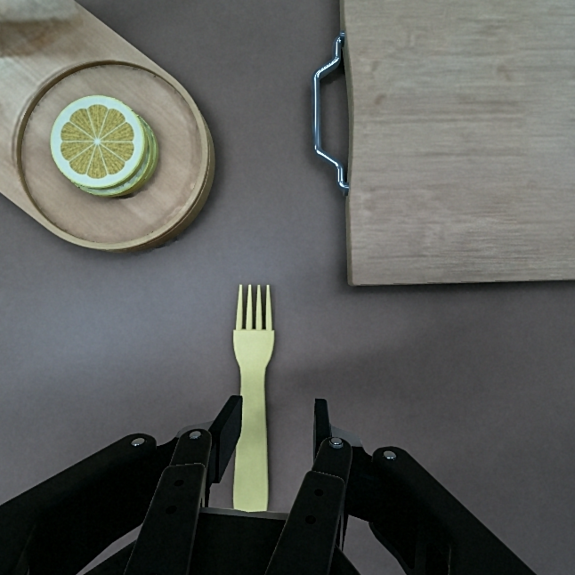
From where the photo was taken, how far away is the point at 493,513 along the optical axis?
195mm

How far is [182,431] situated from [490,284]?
21.3 centimetres

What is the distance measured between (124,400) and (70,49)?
0.237 metres

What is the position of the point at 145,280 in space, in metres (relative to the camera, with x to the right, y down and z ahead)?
(-0.099, -0.005, 0.209)

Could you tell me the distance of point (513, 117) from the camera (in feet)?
0.585

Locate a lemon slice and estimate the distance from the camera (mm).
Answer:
[109, 155], 183 mm

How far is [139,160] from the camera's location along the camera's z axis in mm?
182

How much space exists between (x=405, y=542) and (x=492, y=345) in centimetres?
15.7

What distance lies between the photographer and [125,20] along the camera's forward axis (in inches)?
8.29

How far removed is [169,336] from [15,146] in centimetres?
15.7

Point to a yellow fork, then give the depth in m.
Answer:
[245, 344], 0.200 m

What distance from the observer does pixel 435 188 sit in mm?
181

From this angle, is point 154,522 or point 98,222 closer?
point 154,522

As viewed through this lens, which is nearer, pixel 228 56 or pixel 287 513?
pixel 287 513

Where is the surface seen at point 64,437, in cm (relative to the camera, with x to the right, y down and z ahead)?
(-15.5, 10.5, 21.1)

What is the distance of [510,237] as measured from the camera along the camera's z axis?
0.178 metres

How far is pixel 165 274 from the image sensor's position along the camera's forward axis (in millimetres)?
208

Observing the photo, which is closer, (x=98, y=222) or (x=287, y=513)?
(x=287, y=513)

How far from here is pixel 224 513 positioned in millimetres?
80
